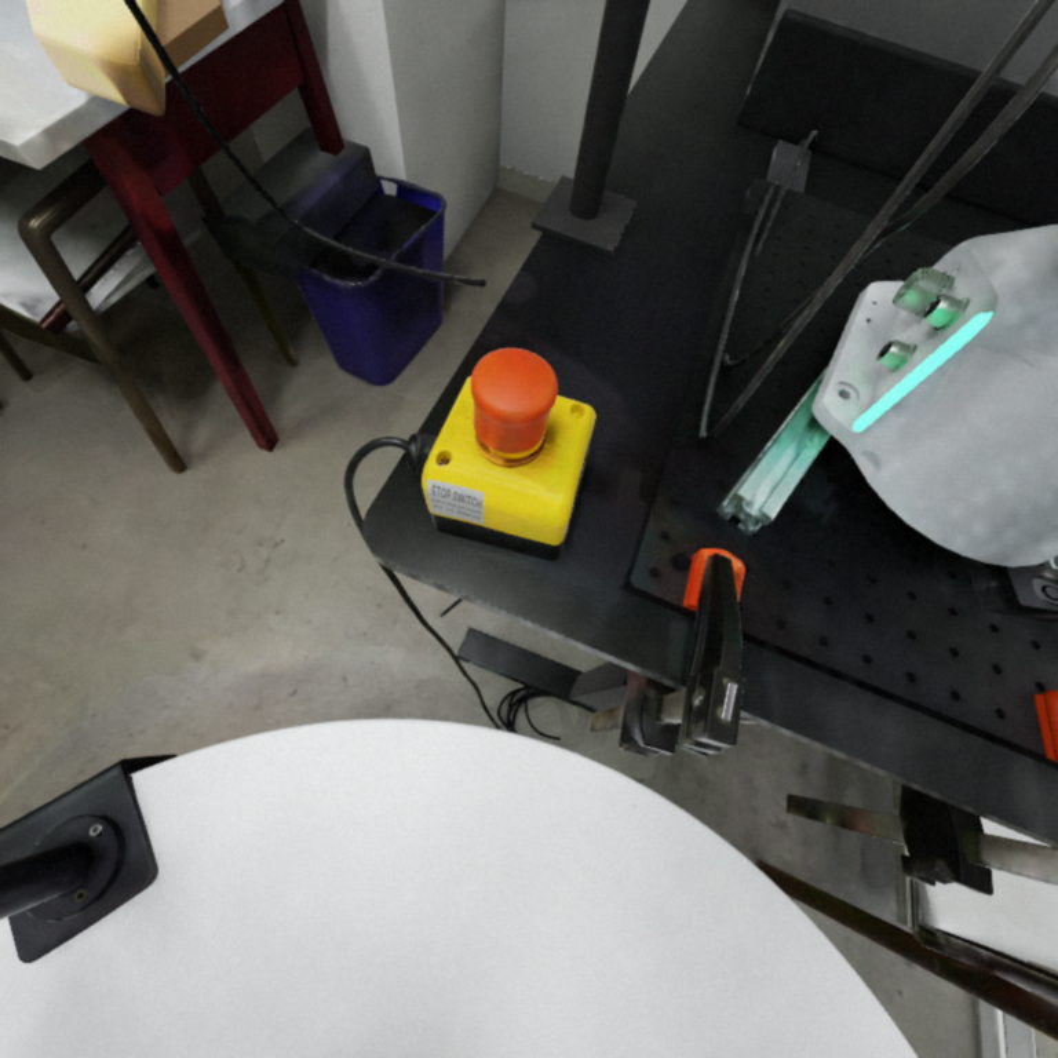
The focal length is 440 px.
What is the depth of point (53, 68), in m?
0.602
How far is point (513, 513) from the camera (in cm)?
21.7
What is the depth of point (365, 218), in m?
1.153
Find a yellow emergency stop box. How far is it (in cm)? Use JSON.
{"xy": [517, 515], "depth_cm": 21.8}
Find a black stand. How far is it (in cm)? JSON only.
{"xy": [61, 894], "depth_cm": 27.8}
